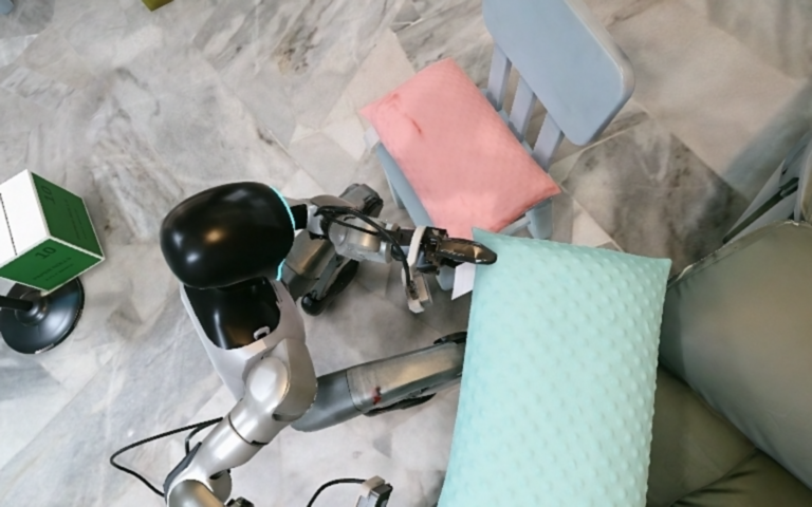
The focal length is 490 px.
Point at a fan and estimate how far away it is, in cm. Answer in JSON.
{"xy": [59, 311], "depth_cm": 147.1}
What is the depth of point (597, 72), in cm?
71.9
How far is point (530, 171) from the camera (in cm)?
96.1
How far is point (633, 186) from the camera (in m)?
1.284
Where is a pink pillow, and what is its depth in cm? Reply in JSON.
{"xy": [457, 137], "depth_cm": 100.3}
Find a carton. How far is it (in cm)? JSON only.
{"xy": [55, 248], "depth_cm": 138.2}
